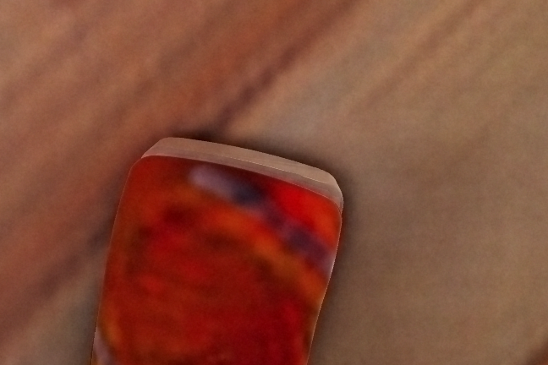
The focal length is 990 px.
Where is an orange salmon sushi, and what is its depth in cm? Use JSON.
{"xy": [236, 316], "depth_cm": 12.8}
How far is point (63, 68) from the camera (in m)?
0.156
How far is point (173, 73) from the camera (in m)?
0.157
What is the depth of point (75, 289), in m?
0.155
